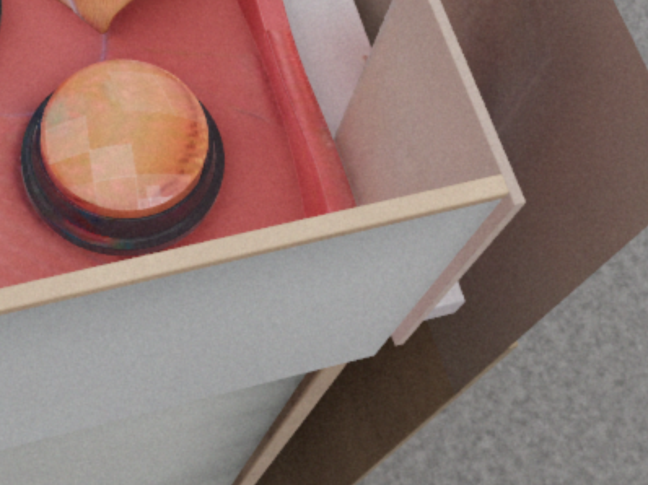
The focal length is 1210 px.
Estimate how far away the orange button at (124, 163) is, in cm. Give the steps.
Physical span ≈ 8.3 cm
Edge pixels: (52, 91), (191, 230)
Span in pixels = √((191 − 52)² + (230 − 91)²) = 197 px
Distance from the camera = focal length × physical span / span in pixels = 1210 × 8.3 / 197 = 51.0 cm
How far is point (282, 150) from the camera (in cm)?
54.1
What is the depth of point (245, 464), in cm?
83.1
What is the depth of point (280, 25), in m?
0.55
